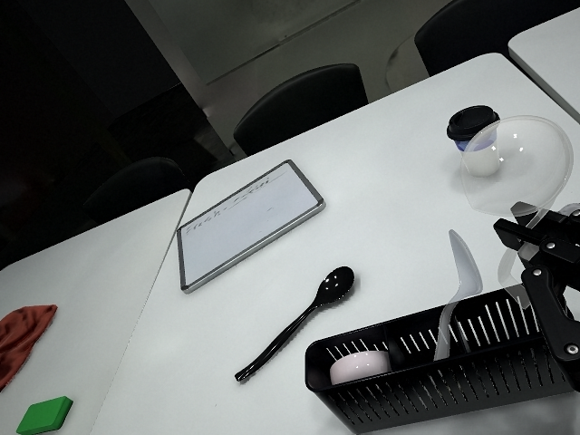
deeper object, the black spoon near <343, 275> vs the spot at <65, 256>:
The spot at <65, 256>.
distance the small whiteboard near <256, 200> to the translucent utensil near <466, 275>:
65.4 centimeters.
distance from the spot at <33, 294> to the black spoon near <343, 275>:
106.0 centimeters.
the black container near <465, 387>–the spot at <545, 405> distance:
8.7 centimeters.
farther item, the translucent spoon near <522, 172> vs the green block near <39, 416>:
The green block.
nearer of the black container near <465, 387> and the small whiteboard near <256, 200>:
The black container.
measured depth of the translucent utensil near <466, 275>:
41.8 centimeters.
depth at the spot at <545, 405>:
42.0 centimeters.
